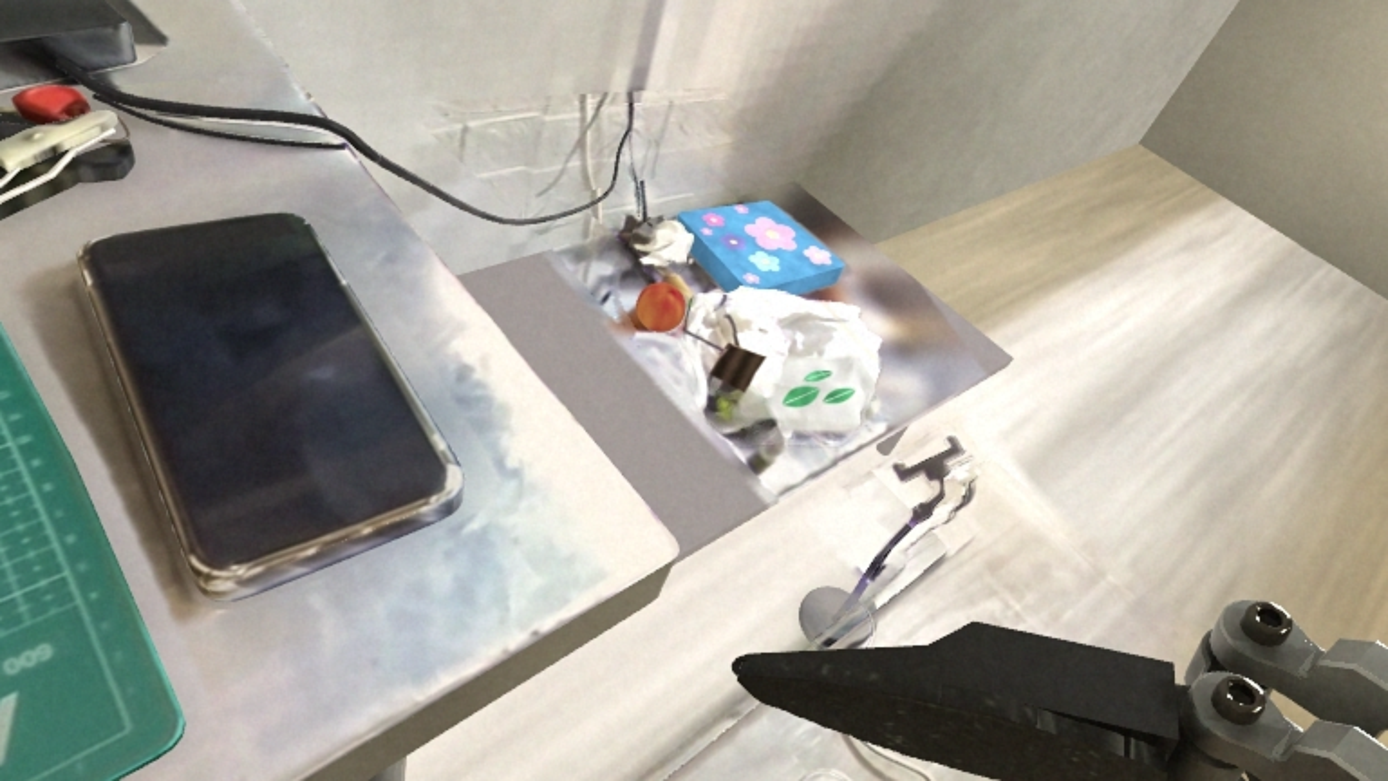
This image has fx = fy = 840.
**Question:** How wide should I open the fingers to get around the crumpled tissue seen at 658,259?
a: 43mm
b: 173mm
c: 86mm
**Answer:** c

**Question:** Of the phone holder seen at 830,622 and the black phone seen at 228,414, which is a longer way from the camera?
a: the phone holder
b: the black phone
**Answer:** a

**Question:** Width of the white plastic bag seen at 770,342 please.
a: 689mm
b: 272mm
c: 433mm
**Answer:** b

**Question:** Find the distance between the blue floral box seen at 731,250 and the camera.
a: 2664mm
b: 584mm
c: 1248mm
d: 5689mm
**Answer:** c

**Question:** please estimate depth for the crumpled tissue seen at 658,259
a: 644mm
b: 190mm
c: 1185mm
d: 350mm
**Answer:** c

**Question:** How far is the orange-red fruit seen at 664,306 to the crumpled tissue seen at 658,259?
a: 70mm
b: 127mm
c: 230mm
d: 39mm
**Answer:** b

